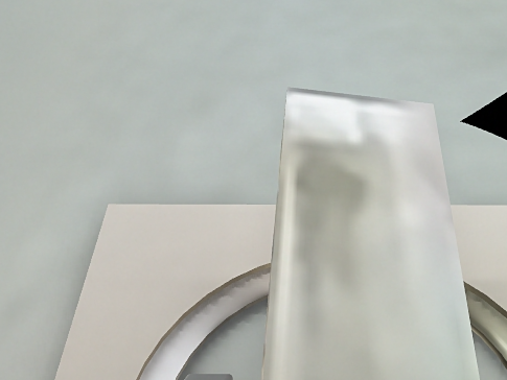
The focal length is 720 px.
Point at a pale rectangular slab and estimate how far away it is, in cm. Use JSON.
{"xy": [353, 200], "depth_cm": 12.7}
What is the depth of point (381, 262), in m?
0.12
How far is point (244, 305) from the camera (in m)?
0.17
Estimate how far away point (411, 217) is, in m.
0.13
